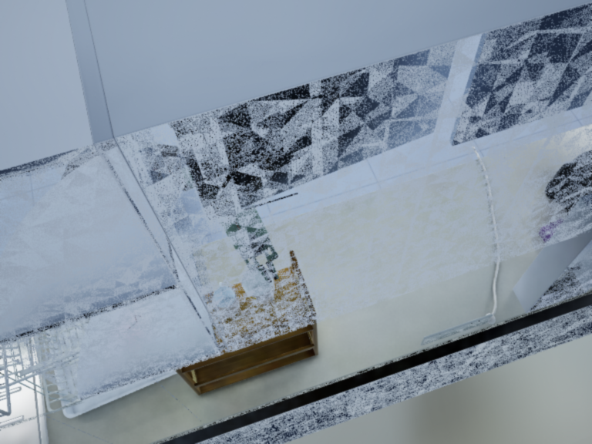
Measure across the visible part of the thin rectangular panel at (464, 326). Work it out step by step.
Physical size: about 23.5 cm
Endpoints: (421, 341), (491, 317)
Size in the image = sqrt((491 - 421)^2 + (341 - 317)^2) = 74 px
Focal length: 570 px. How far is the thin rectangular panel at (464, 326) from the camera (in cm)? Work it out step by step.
Distance = focal length * physical size / size in the image = 570 * 23.5 / 74 = 181.0 cm
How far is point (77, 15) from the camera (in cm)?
65.5
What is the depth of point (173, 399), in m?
1.77
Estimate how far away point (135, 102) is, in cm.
58.8
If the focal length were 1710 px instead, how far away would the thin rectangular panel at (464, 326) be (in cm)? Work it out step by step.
Distance = focal length * physical size / size in the image = 1710 * 23.5 / 74 = 543.0 cm
